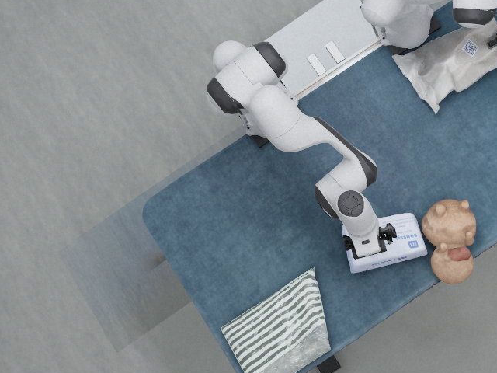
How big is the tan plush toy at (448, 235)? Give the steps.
Real size ≈ 24.0 cm
Edges: (448, 198), (448, 283)
Apparent size = 283 − 198 = 85 px
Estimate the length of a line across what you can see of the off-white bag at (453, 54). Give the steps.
Real size ≈ 18.3 cm
Edges: (444, 35), (470, 86)
Apparent size = √((470 − 444)² + (86 − 35)²) = 57 px
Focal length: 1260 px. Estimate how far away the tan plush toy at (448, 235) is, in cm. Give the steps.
Distance from the camera = focal length × real size ÷ apparent size = 1260 × 24.0 ÷ 85 = 355.8 cm
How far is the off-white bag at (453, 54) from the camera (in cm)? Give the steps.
Distance from the camera = focal length × real size ÷ apparent size = 1260 × 18.3 ÷ 57 = 404.5 cm
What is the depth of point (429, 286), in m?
3.635
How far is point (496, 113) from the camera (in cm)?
374.7
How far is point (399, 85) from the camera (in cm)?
382.6
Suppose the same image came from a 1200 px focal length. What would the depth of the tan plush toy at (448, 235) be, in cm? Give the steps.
Distance from the camera = focal length × real size ÷ apparent size = 1200 × 24.0 ÷ 85 = 338.8 cm
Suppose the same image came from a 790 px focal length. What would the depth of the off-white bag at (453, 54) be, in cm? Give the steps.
Distance from the camera = focal length × real size ÷ apparent size = 790 × 18.3 ÷ 57 = 253.6 cm
